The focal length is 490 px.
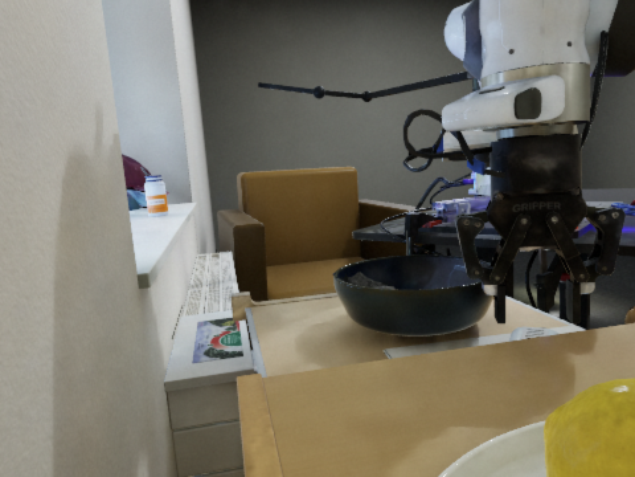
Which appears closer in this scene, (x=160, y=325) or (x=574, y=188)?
(x=574, y=188)

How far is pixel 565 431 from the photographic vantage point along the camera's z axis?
16.8 centimetres

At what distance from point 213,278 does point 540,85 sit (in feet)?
3.376

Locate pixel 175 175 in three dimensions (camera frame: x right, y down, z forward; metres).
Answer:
(-0.498, -0.220, 1.717)

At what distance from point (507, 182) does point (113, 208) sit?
0.360m

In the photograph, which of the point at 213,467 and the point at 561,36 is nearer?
the point at 561,36

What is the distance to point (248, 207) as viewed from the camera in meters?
2.178

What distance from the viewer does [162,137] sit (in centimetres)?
169.1

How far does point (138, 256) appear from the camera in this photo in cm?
66.9

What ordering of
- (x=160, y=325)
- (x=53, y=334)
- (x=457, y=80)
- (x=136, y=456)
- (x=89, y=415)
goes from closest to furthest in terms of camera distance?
(x=53, y=334) < (x=89, y=415) < (x=136, y=456) < (x=160, y=325) < (x=457, y=80)

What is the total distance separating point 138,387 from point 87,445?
7.05 inches

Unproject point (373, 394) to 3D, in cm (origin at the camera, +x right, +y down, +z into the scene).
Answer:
(3.8, 10.5, 32.8)

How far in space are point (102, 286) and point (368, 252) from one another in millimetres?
1920

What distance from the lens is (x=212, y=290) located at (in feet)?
3.773

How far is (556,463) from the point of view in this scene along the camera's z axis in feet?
0.548

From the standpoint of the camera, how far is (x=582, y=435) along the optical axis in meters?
0.161

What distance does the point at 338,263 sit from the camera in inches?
87.78

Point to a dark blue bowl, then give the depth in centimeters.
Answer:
(414, 309), 47.8 centimeters
